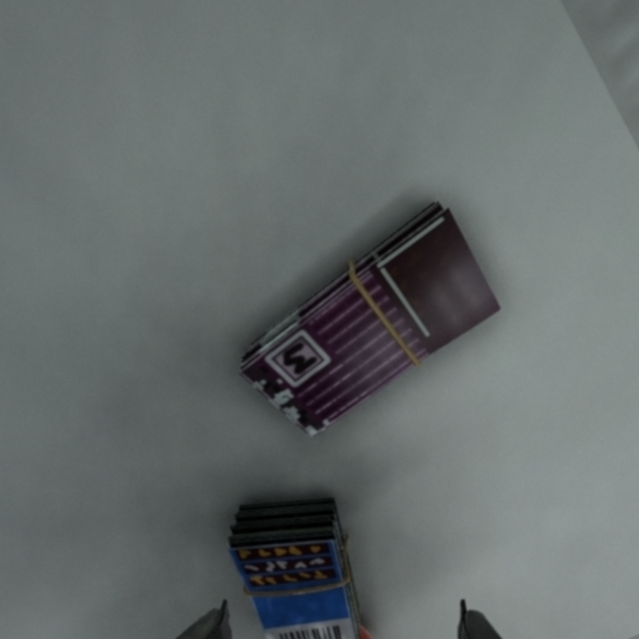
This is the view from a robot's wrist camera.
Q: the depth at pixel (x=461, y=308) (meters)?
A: 0.09 m
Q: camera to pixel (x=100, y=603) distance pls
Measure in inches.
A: 5 in
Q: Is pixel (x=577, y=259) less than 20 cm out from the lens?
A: Yes
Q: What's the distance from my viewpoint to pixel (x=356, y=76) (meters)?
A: 0.09 m
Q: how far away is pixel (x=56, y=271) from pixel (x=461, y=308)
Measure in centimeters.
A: 9 cm
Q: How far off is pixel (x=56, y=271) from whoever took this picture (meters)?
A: 0.10 m
